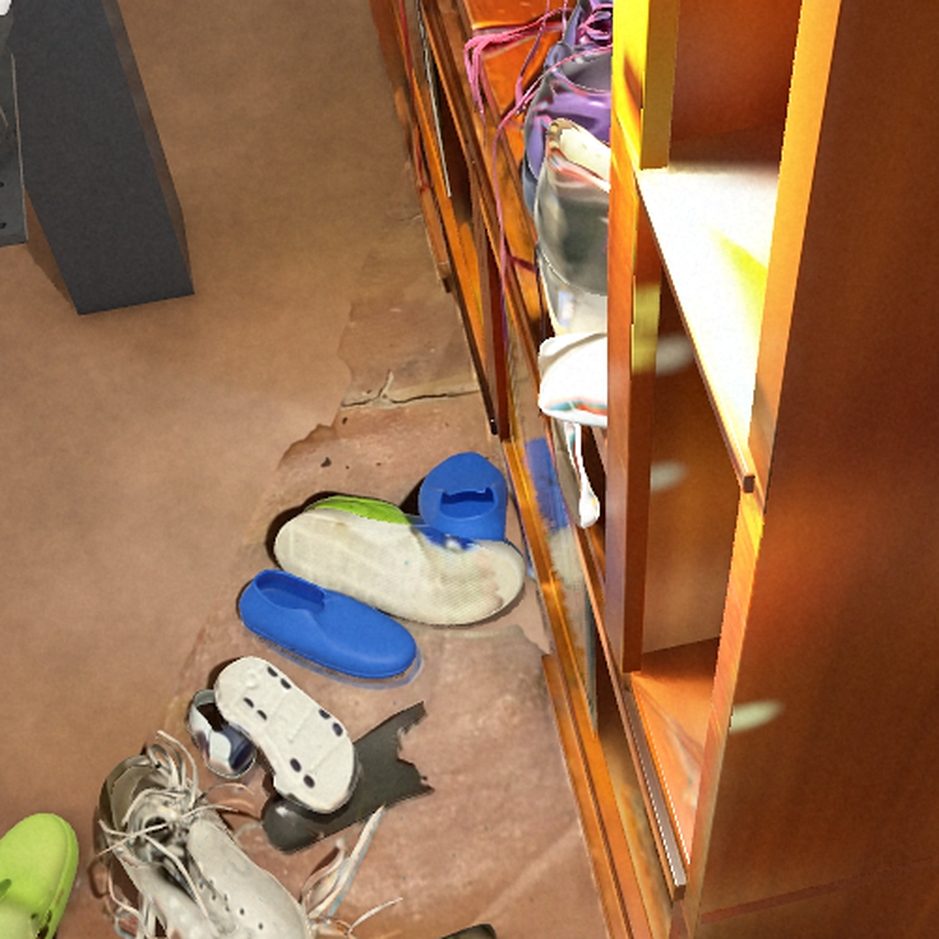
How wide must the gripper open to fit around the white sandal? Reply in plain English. Around 7 centimetres, I'd say.
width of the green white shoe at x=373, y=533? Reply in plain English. It's about 11 centimetres across.
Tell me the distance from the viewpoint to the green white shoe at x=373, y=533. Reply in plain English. About 164 centimetres from the camera.
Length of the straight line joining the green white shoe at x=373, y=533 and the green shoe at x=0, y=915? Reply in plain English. It's about 51 centimetres.
